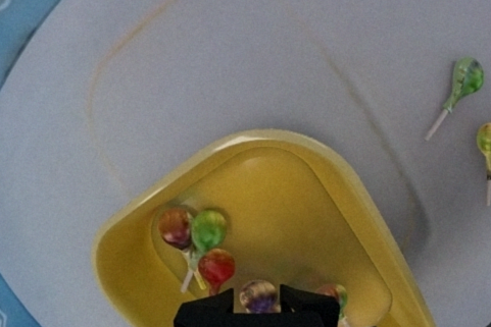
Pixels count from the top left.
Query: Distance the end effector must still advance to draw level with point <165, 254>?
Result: 0.7 centimetres
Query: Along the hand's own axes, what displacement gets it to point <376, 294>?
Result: 10.6 centimetres to the right, 1.7 centimetres down, 0.5 centimetres forward
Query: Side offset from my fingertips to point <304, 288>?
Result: 3.9 centimetres to the right
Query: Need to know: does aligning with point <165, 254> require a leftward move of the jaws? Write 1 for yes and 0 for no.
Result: 1
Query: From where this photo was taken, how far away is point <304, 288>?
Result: 18.1 centimetres
